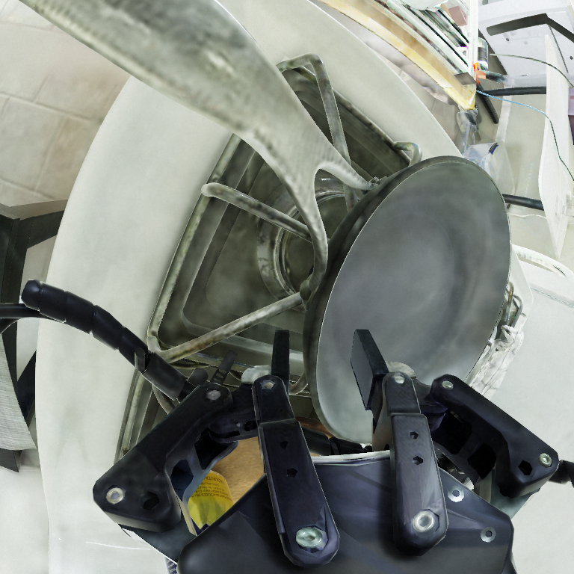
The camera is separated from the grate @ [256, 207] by 5.3 inches.
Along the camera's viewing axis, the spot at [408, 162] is 8.0 inches out.
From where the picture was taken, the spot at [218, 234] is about 7.2 inches away.
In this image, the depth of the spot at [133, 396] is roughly 6.8 inches.
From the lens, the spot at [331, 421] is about 6.0 inches away.
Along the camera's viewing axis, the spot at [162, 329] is 6.7 inches out.
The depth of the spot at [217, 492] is 5.6 inches.
